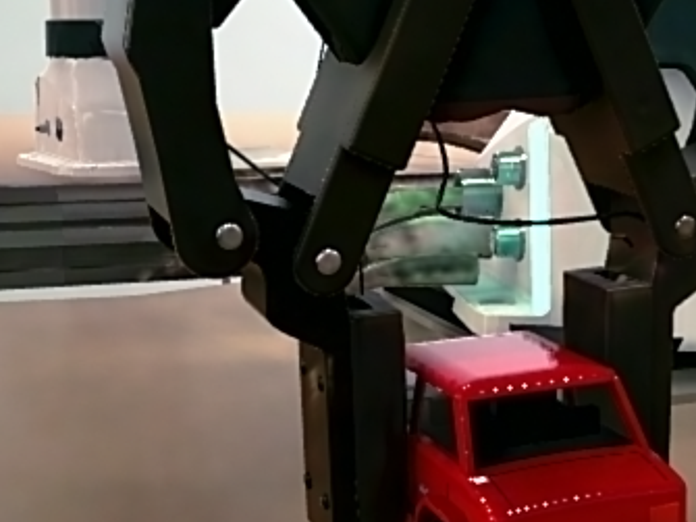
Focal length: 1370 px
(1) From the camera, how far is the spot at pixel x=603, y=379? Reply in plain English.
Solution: 25.6 centimetres.
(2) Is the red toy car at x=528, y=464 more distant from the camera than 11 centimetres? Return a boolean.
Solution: true
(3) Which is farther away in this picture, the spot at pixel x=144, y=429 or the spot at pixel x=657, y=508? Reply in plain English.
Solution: I think the spot at pixel x=144, y=429.
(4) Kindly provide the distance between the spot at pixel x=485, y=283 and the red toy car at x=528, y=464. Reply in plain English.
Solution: Around 36.1 centimetres.
